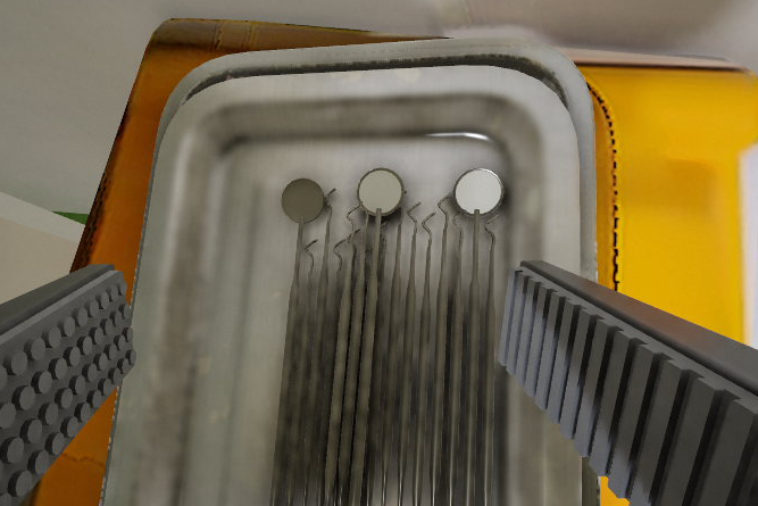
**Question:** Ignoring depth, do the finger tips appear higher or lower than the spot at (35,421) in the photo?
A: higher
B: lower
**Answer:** A

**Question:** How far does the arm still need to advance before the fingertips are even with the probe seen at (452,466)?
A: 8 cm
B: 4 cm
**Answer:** B

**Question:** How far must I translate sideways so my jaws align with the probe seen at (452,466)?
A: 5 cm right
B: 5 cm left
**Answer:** A

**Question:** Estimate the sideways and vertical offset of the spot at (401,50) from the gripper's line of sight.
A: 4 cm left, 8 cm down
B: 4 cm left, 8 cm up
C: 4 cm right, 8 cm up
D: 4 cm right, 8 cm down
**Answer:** C

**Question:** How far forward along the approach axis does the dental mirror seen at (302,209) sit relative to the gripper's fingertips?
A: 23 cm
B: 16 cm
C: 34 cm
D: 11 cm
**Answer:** D

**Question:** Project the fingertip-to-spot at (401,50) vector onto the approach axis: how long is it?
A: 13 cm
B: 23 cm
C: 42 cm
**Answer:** A

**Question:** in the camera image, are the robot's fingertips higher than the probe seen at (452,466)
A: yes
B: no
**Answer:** A

